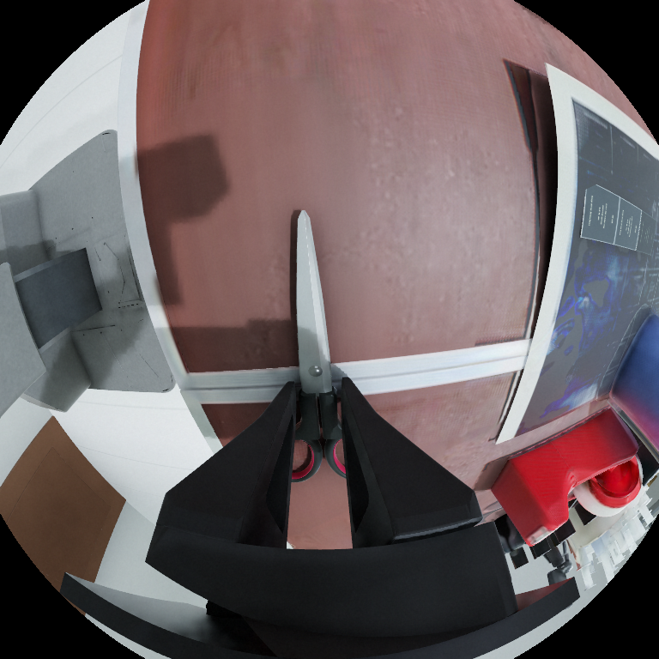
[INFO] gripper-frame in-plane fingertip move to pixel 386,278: 0.03 metres right and 0.05 metres up.
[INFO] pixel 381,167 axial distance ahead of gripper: 0.01 metres.
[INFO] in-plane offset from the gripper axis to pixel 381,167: 0.02 metres right and 0.09 metres up.
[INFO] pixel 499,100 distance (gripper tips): 0.15 metres.
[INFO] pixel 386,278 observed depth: 0.09 metres.
